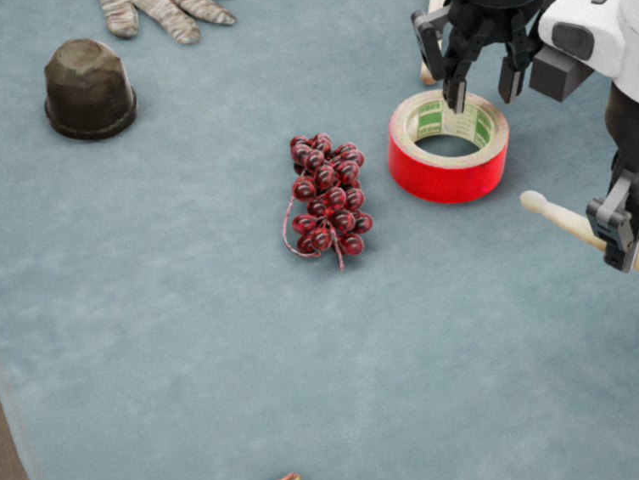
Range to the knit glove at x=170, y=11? 119.3 cm
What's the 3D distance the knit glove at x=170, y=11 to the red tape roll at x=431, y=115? 30.7 cm
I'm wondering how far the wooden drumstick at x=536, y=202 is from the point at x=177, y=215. 30.9 cm
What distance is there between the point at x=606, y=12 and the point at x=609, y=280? 29.4 cm
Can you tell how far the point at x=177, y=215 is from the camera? 101.3 cm
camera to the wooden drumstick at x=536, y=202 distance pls 89.7 cm
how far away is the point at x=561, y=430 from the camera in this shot 86.4 cm
